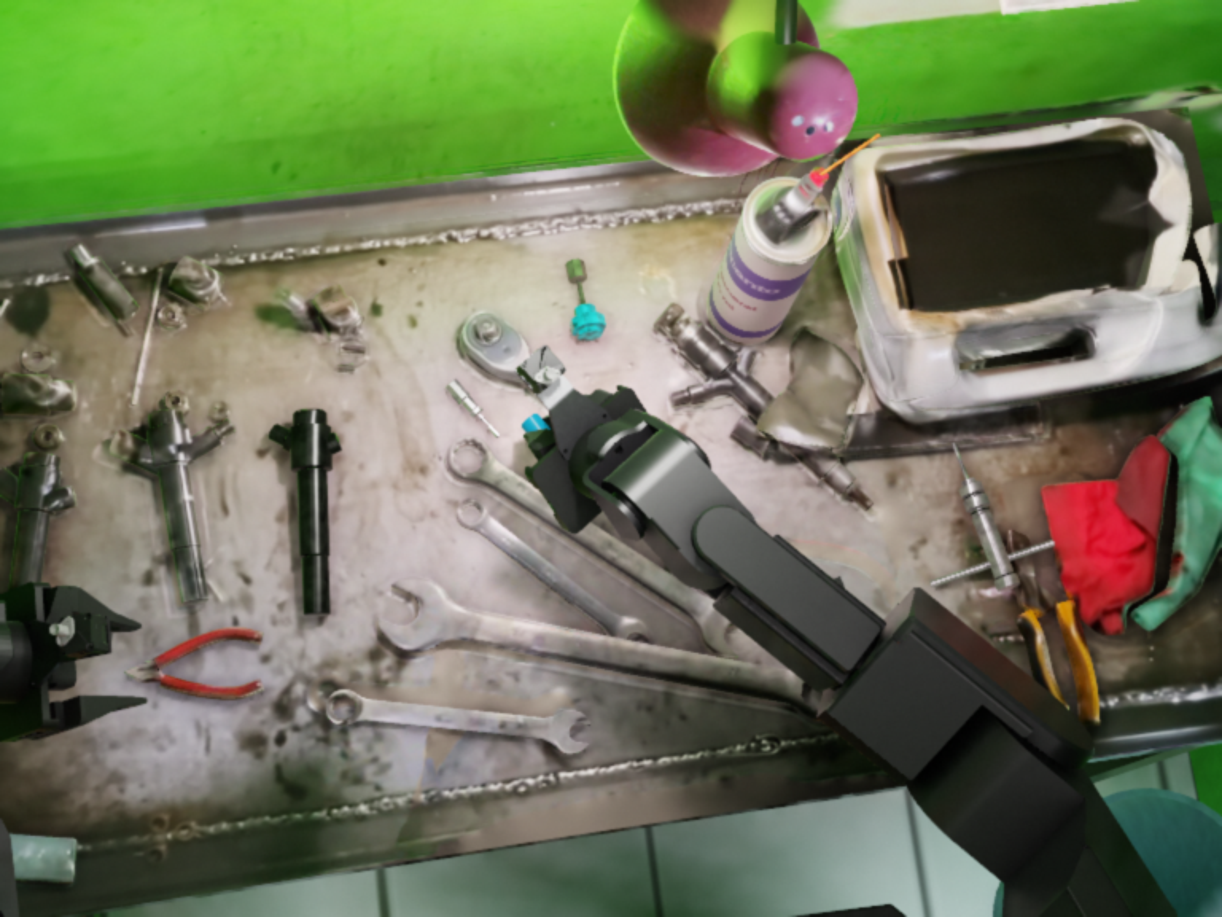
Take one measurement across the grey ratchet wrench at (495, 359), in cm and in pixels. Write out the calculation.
True size ≈ 4.6 cm
Opposite edges: (485, 377), (516, 329)
Size in the image = sqrt((516 - 485)^2 + (377 - 329)^2) = 57 px
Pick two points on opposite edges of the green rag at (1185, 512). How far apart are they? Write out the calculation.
True size ≈ 18.2 cm
Opposite edges: (1170, 615), (1203, 398)
Size in the image = sqrt((1203 - 1170)^2 + (615 - 398)^2) = 219 px
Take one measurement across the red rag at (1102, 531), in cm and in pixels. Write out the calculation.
True size ≈ 8.6 cm
Opposite edges: (1048, 524), (1157, 538)
Size in the image = sqrt((1157 - 1048)^2 + (538 - 524)^2) = 110 px
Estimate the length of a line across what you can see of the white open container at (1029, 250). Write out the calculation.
True size ≈ 21.6 cm
Opposite edges: (1014, 130), (1049, 399)
Size in the image = sqrt((1049 - 1014)^2 + (399 - 130)^2) = 271 px
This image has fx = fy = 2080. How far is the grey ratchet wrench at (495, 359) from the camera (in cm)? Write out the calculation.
Depth = focal length * true size / size in the image = 2080 * 4.6 / 57 = 167.9 cm
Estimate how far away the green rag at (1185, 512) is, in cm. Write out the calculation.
Depth = focal length * true size / size in the image = 2080 * 18.2 / 219 = 172.9 cm
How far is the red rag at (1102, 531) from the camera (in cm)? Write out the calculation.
Depth = focal length * true size / size in the image = 2080 * 8.6 / 110 = 162.6 cm
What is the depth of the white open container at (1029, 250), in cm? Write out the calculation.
Depth = focal length * true size / size in the image = 2080 * 21.6 / 271 = 165.8 cm
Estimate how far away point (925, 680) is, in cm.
142.5
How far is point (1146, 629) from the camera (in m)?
1.667
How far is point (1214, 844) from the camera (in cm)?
213.5
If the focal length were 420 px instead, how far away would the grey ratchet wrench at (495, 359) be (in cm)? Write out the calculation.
Depth = focal length * true size / size in the image = 420 * 4.6 / 57 = 33.9 cm
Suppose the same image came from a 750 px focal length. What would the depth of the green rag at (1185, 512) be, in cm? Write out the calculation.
Depth = focal length * true size / size in the image = 750 * 18.2 / 219 = 62.3 cm
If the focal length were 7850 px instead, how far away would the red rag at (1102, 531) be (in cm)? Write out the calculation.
Depth = focal length * true size / size in the image = 7850 * 8.6 / 110 = 613.7 cm
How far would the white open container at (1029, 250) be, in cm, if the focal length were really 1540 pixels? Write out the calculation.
Depth = focal length * true size / size in the image = 1540 * 21.6 / 271 = 122.7 cm
